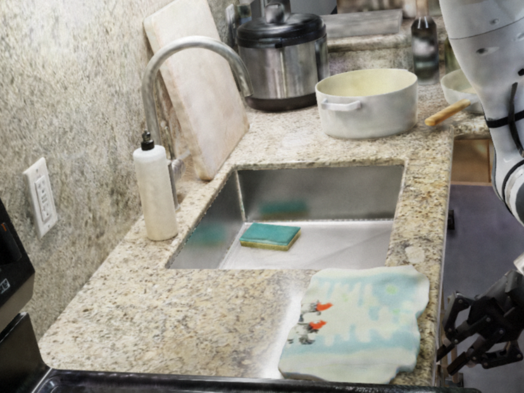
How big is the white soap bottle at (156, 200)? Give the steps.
True size ~ 17.8 cm
Endpoints: (148, 150), (163, 239)
Size in the image = sqrt((163 - 148)**2 + (239 - 150)**2) = 90 px
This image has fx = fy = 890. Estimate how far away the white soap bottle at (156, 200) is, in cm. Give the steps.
Distance from the camera = focal length * true size / size in the image = 890 * 17.8 / 90 = 176.0 cm
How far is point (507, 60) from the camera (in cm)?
115.3
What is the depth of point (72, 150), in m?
1.55
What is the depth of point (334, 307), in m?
1.34
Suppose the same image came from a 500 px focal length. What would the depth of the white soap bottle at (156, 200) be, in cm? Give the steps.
Distance from the camera = focal length * true size / size in the image = 500 * 17.8 / 90 = 98.9 cm
